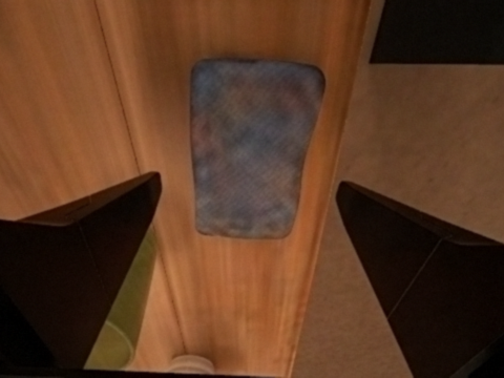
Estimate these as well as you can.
For the blue grey sponge, the width is 6.4 cm.
A ruler laid along the blue grey sponge would read about 10.6 cm.
